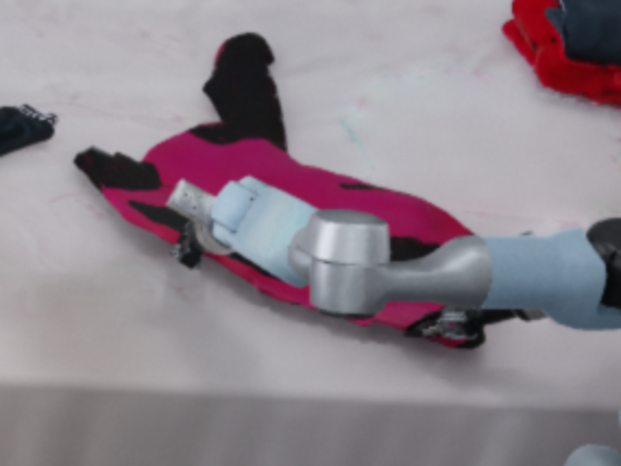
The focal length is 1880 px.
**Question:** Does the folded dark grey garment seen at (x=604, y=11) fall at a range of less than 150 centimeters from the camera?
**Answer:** No

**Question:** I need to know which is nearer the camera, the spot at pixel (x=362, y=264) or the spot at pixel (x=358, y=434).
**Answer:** The spot at pixel (x=362, y=264)

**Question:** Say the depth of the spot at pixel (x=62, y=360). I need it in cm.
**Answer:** 256 centimeters

